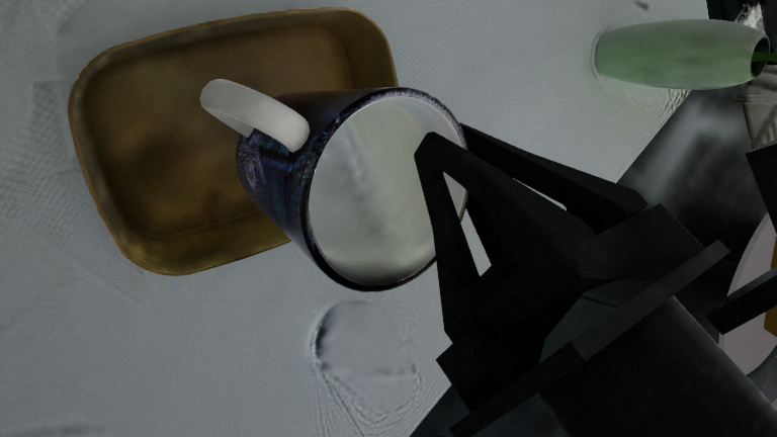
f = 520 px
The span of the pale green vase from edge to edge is 5.5 centimeters.
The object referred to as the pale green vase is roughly 12.2 centimeters long.
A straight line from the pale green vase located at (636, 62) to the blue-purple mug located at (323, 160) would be 31.0 centimeters long.
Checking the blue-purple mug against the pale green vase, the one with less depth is the blue-purple mug.
